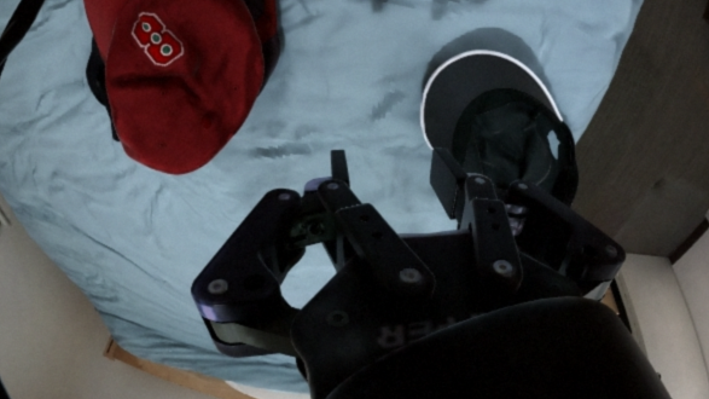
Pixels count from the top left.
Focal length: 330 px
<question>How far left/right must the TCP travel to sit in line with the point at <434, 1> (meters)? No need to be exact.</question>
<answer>right: 0.07 meters</answer>
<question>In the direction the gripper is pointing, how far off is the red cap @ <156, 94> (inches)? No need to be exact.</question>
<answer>4 inches</answer>
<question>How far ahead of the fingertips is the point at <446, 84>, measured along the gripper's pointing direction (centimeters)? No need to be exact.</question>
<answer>16 centimeters</answer>
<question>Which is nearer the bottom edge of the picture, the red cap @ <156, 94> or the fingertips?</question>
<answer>the fingertips</answer>
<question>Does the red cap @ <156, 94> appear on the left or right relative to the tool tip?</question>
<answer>left</answer>
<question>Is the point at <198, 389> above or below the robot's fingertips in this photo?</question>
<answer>below</answer>
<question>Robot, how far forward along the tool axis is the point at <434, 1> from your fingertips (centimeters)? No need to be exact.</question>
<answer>17 centimeters</answer>
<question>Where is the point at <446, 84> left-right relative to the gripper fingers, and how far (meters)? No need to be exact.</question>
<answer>right: 0.09 meters</answer>
